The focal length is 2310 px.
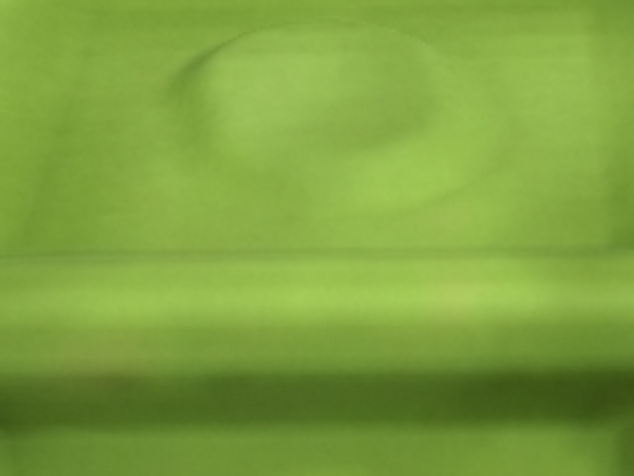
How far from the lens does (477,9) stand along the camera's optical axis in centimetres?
15.9

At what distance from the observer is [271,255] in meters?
0.128

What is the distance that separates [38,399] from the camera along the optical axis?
12.6cm

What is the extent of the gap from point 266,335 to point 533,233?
0.018 m

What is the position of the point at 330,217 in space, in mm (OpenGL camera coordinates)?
(1, 1, -134)

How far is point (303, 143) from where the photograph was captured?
13.7cm

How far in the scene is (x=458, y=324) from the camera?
0.121 metres

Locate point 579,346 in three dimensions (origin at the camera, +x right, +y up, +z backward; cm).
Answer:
(1.4, -0.6, -12.1)

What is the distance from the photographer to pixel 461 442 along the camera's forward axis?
12.8 cm

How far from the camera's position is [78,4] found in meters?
0.161

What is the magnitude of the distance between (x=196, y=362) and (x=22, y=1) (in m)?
0.044

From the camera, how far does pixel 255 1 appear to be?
16.1 cm

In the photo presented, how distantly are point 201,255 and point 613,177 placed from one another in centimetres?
2.5

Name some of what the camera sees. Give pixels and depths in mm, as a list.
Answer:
- lime cube [488, 279]: 122 mm
